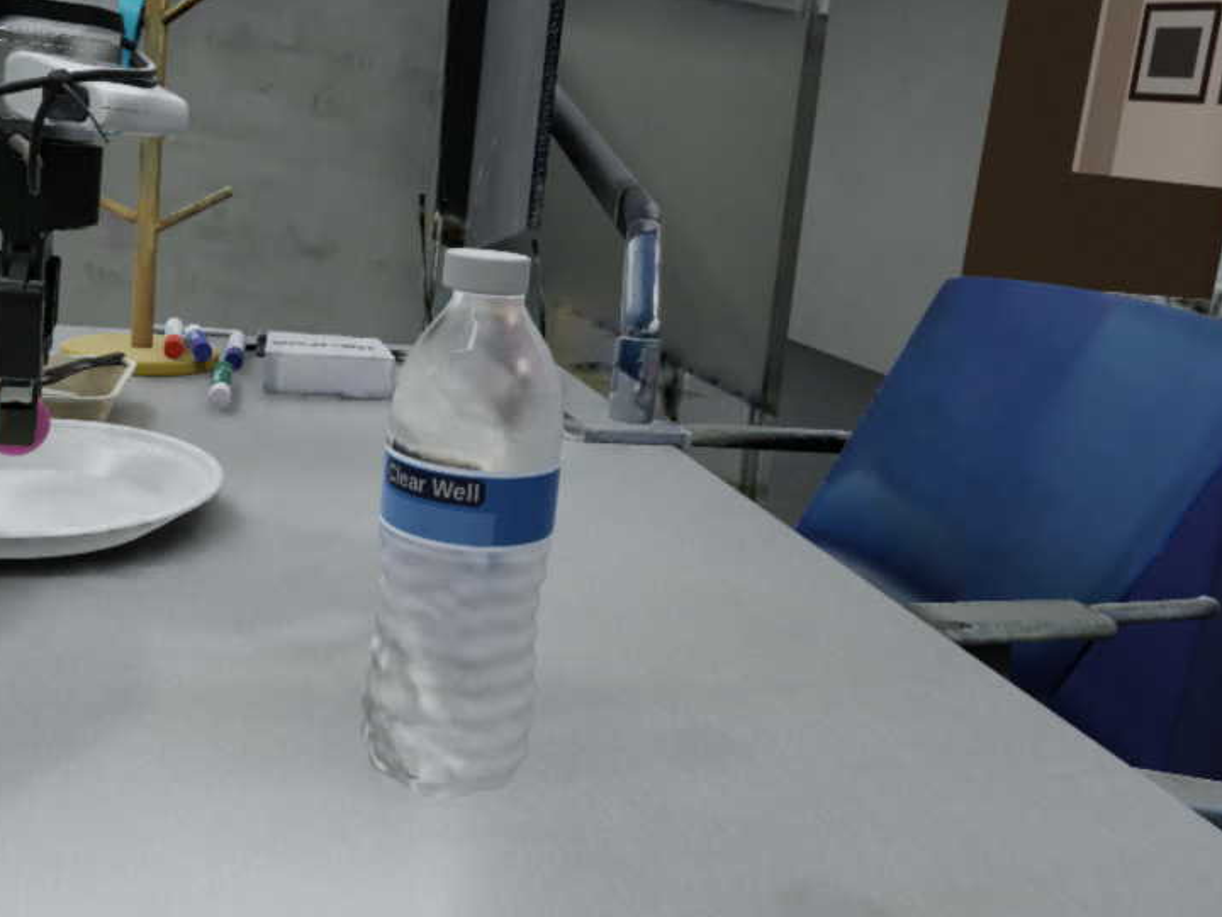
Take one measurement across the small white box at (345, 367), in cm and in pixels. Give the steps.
True size ≈ 11.1 cm
Edge pixels: (264, 362), (393, 370)
Apparent size = √((393 − 264)² + (370 − 362)²) = 129 px
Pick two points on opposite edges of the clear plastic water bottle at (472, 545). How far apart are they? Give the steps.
True size ≈ 5.9 cm
Edge pixels: (380, 537), (549, 553)
Apparent size = √((549 − 380)² + (553 − 537)²) = 170 px
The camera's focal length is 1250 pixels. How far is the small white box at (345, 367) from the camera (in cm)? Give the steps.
Distance = focal length × true size / apparent size = 1250 × 11.1 / 129 = 107.6 cm
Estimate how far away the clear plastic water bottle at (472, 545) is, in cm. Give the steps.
Distance = focal length × true size / apparent size = 1250 × 5.9 / 170 = 43.4 cm
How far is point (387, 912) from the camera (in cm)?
38.0
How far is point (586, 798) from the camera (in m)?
0.46
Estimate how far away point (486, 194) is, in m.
1.63
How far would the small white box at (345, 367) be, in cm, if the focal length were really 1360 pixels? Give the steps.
Distance = focal length × true size / apparent size = 1360 × 11.1 / 129 = 117.0 cm
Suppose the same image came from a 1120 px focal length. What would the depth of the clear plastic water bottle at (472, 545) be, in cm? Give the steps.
Distance = focal length × true size / apparent size = 1120 × 5.9 / 170 = 38.9 cm
